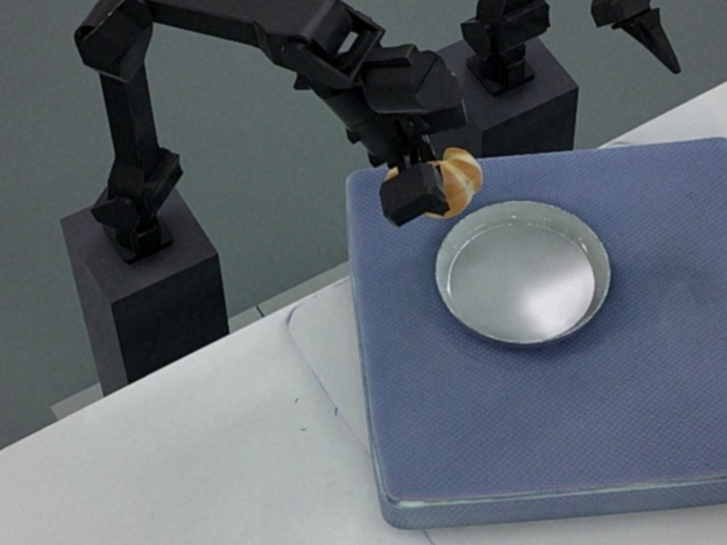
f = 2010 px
> From the surface at (425, 413), how far is the plate seen at (547, 274)?
A: 0.04 metres
B: 0.10 metres
C: 0.21 metres
C: 0.21 metres
> Depth estimate for the plate seen at (547, 274), please.
A: 0.98 metres
B: 2.11 metres
B: 2.11 metres
> Camera-to-surface at (197, 432) range?
A: 1.13 metres
B: 2.07 metres
B: 2.07 metres
> Which object, the surface at (202, 94) or the surface at (425, 413), has more distance to the camera?
A: the surface at (425, 413)
B: the surface at (202, 94)
B: the surface at (202, 94)
